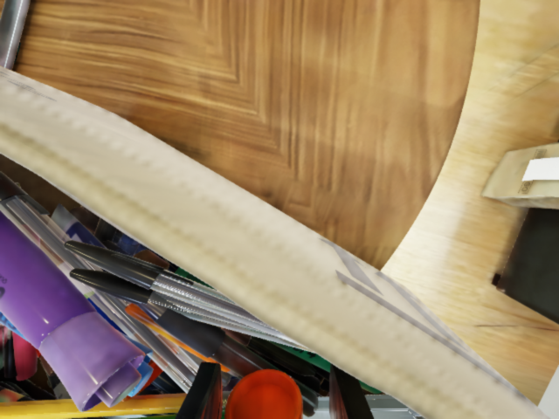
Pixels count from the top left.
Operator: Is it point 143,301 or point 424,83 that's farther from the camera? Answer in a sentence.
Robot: I think point 424,83.
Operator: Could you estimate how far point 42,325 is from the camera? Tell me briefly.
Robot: About 6 centimeters.
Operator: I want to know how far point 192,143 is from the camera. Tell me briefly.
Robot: Maybe 14 centimeters.
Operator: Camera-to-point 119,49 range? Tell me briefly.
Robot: Depth: 14 centimeters.
